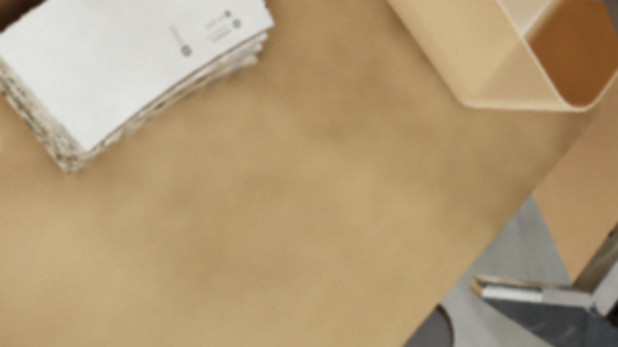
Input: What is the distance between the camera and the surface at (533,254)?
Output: 166.3 centimeters.
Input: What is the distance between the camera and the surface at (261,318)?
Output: 44.4 centimeters.
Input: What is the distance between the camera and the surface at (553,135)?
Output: 54.3 centimeters.
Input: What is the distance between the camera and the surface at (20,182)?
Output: 38.2 centimeters.
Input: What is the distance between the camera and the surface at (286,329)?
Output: 45.1 centimeters.
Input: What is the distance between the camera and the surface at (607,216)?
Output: 152.2 centimeters.
